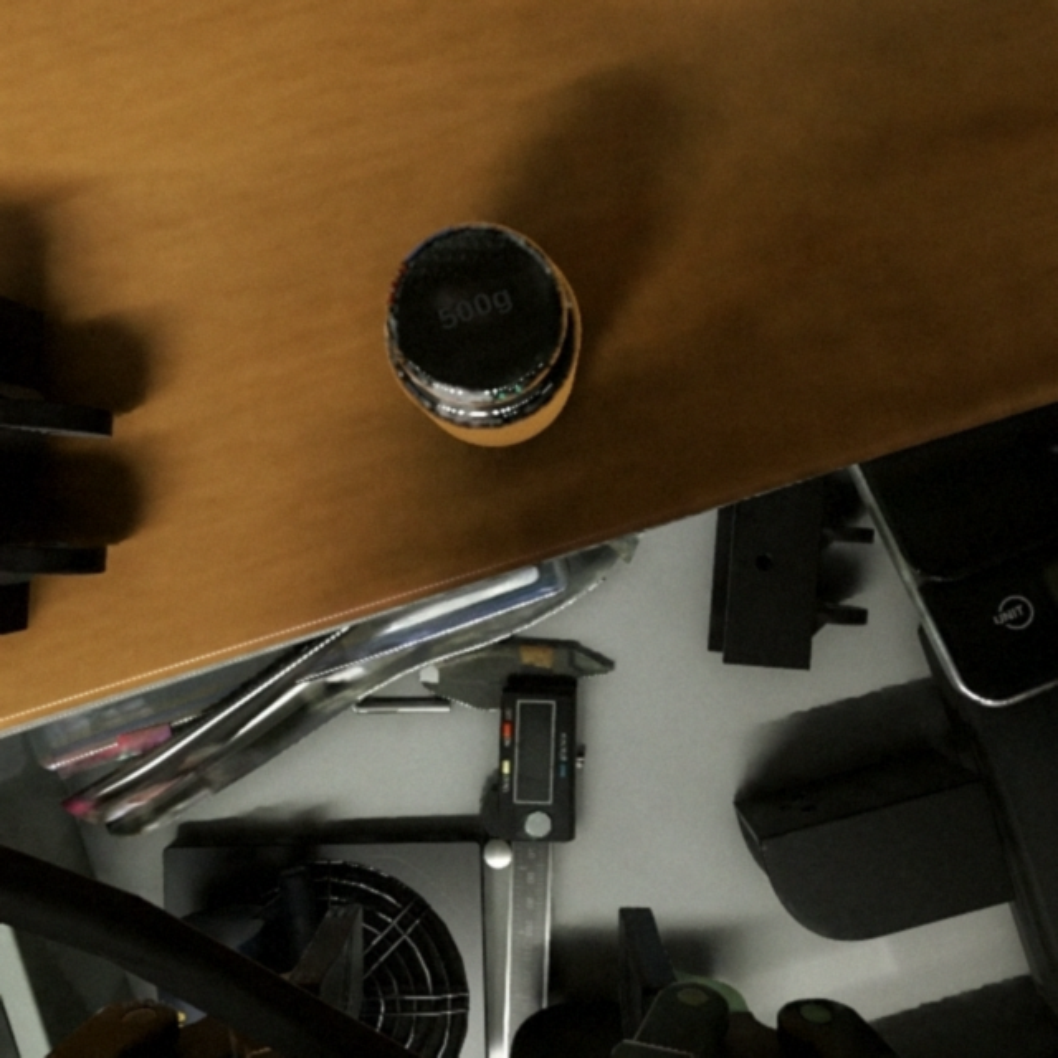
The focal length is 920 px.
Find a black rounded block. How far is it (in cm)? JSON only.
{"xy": [850, 858], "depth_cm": 32.3}
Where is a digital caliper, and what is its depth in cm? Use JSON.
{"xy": [531, 700], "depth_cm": 35.6}
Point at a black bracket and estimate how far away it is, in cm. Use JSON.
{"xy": [776, 589], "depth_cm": 33.2}
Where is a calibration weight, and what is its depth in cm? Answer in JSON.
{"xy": [483, 369], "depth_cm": 15.9}
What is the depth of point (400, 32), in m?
0.218
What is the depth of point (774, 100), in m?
0.217
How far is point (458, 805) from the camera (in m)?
0.370
